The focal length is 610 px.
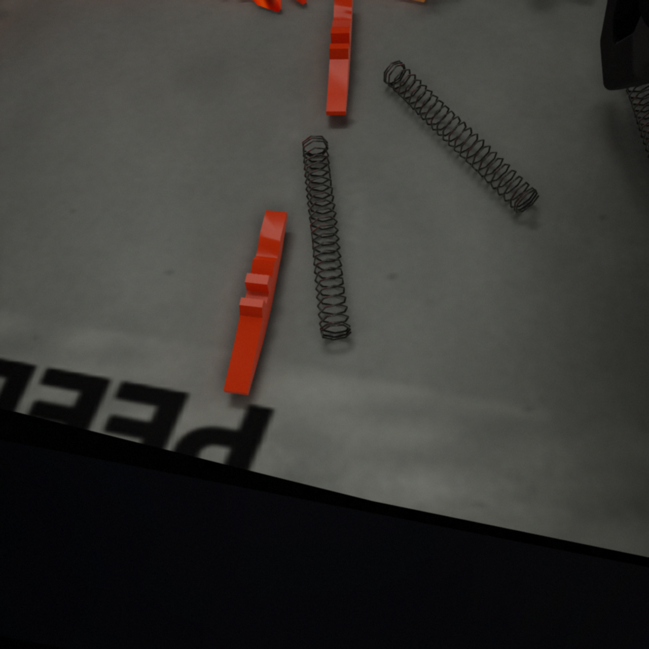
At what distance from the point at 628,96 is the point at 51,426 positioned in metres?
0.911

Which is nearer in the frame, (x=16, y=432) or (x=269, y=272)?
(x=269, y=272)

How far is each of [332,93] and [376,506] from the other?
72.4cm

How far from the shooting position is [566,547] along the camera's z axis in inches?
30.91

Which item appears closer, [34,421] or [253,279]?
[253,279]

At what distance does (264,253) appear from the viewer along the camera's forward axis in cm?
15.1

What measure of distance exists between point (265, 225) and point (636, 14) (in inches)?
3.94

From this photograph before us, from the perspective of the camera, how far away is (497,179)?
161 mm

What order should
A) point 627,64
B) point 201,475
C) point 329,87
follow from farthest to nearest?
point 201,475 → point 329,87 → point 627,64

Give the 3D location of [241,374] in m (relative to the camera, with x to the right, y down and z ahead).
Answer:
(-0.019, 0.011, 0.138)

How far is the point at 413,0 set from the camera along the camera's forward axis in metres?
0.194

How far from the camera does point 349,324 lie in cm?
14.1

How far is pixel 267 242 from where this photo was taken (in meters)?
0.152

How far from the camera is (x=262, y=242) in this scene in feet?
0.498

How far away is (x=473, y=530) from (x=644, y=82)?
2.457ft

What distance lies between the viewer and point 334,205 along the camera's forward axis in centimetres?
15.7

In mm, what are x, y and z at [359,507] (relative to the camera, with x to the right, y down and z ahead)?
(47, 245, 825)
